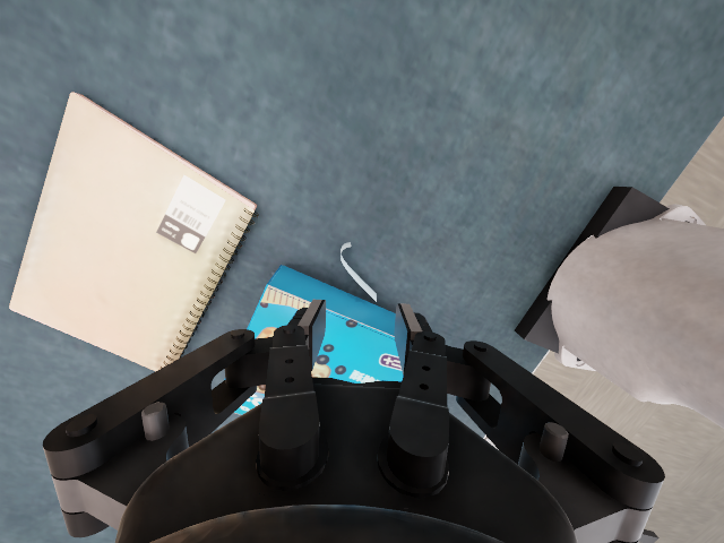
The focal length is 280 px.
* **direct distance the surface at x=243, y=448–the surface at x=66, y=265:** 314 millimeters
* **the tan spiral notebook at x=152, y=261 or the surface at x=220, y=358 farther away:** The tan spiral notebook at x=152, y=261
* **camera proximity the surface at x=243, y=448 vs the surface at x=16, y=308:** The surface at x=243, y=448
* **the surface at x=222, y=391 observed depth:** 104 millimeters
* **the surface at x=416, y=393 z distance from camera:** 71 millimeters
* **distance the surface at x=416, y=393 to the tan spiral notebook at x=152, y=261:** 281 millimeters
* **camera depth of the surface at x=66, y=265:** 252 millimeters
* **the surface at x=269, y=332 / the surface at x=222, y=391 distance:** 134 millimeters
